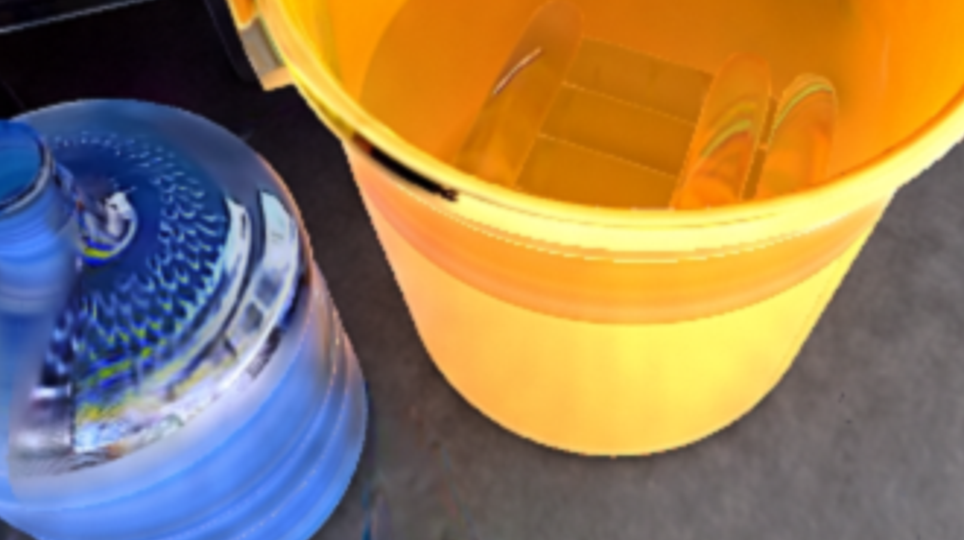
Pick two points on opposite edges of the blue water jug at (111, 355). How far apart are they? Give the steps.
Real span ≈ 26.3 cm
Edges: (8, 522), (242, 143)
Span in the image = √((242 - 8)² + (522 - 143)²) = 445 px
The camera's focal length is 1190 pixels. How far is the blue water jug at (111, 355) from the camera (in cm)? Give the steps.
Depth = focal length × real span / span in the image = 1190 × 26.3 / 445 = 70.3 cm
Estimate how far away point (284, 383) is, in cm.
74.7
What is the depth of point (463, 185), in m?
0.554
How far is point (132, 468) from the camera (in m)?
0.661
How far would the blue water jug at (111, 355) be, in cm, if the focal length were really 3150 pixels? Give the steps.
Depth = focal length × real span / span in the image = 3150 × 26.3 / 445 = 186.2 cm
